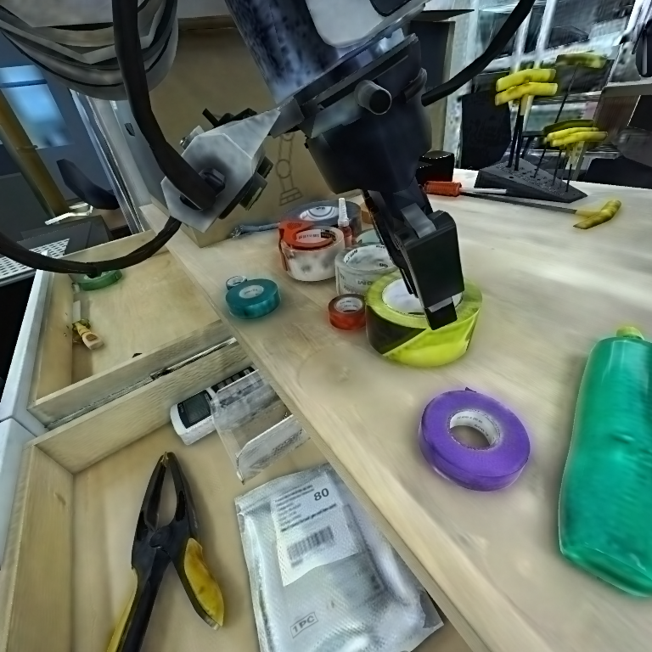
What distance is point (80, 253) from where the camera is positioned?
3.071 ft

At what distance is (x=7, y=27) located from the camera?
13.1 centimetres

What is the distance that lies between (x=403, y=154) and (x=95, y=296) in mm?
983

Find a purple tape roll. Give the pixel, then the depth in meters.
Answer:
(452, 407), 0.239 meters

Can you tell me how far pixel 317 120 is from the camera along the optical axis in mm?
158

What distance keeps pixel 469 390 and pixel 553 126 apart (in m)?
0.623

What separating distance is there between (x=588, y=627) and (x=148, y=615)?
13.59 inches

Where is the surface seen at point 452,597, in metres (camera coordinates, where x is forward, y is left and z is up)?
(0.168, -0.069, -0.149)

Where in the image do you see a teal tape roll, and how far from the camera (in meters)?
(255, 295), 0.445 meters

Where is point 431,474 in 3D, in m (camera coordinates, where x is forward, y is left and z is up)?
(0.221, -0.076, -0.107)

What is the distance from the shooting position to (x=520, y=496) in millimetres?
203

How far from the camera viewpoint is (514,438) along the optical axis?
0.214m

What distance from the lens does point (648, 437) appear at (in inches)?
7.52

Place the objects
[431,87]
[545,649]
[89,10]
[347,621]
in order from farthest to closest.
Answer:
[431,87] > [347,621] > [545,649] > [89,10]

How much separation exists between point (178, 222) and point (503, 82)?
0.714 m

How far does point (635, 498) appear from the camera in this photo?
6.58 inches

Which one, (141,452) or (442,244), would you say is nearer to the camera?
(442,244)

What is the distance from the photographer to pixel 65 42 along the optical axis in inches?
5.05

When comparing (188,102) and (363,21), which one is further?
(188,102)
